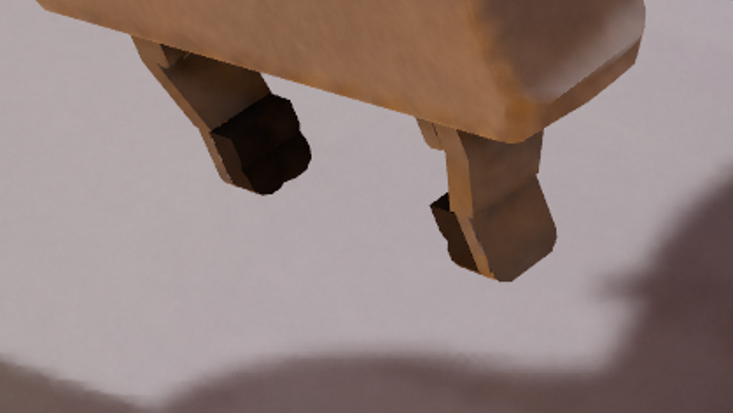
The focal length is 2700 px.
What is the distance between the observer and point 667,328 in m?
0.759

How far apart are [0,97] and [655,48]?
19.8 centimetres

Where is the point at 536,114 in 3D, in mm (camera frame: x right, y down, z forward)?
(30, -16, 484)

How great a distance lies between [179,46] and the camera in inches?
22.99

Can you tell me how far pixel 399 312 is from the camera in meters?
0.765

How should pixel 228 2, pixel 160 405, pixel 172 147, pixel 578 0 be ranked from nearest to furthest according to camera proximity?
1. pixel 578 0
2. pixel 228 2
3. pixel 160 405
4. pixel 172 147

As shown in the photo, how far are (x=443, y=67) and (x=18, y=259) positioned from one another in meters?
0.312

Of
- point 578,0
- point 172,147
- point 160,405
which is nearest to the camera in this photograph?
point 578,0

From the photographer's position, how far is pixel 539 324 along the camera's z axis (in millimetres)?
761

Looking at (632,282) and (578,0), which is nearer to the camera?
(578,0)

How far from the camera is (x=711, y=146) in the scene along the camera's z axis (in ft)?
2.612

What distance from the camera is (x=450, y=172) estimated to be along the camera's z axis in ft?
1.740

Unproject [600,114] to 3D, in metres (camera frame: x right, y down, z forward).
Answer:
(0.070, -0.027, 0.804)

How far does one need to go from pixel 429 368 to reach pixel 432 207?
8.27 inches

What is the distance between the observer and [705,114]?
80.3 centimetres

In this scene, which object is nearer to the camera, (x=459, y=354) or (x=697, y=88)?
(x=459, y=354)

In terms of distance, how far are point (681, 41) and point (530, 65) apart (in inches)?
13.69

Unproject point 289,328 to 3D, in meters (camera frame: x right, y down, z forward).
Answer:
(-0.022, 0.034, 0.762)

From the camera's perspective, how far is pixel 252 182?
61.8cm

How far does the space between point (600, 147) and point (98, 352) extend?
6.31 inches

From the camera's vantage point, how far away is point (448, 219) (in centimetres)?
54.5

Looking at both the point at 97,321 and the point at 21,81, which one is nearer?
the point at 97,321

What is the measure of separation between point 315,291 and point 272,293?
0.012 m
